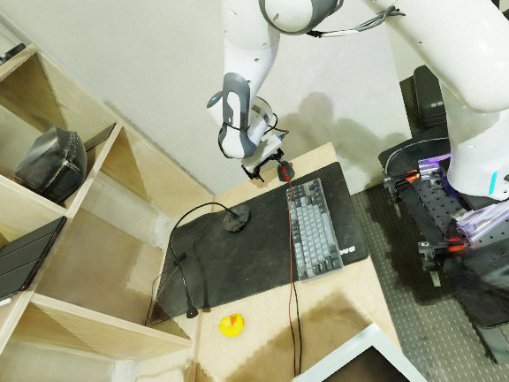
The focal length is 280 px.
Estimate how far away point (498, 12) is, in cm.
40.3
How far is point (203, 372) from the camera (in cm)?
80.5
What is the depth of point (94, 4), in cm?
100.4
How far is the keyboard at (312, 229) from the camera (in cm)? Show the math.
True size ≈ 13.1 cm
Edges: (292, 235), (333, 224)
Apparent size = √((333 − 292)² + (235 − 224)²) = 42 px
Distance = focal length × true size / apparent size = 280 × 13.1 / 42 = 87.3 cm
